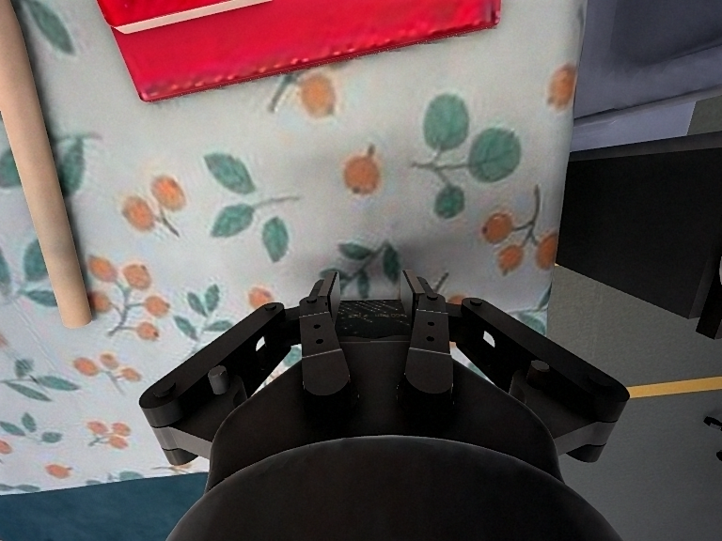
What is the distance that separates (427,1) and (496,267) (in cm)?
17.1

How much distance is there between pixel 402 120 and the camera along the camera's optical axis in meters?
0.153

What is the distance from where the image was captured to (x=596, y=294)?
1030 mm

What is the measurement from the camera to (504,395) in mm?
64

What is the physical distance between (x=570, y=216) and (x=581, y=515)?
0.388 m

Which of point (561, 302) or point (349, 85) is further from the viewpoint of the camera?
point (561, 302)

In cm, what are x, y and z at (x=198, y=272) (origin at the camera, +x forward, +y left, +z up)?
(18.9, 12.9, -0.2)

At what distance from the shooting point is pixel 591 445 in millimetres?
66

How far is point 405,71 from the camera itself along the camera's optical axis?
0.472 feet

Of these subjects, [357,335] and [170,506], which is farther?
[170,506]

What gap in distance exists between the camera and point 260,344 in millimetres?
214

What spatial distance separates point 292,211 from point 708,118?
4.755ft

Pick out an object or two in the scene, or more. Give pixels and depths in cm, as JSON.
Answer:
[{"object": "wooden stick", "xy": [47, 198], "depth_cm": 15.7}]

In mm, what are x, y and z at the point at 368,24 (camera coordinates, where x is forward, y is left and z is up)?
(132, -4, 137)

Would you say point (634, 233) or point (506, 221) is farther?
point (634, 233)

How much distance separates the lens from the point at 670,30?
0.728 ft

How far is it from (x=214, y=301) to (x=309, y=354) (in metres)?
0.164

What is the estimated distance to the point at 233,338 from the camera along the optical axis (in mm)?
90
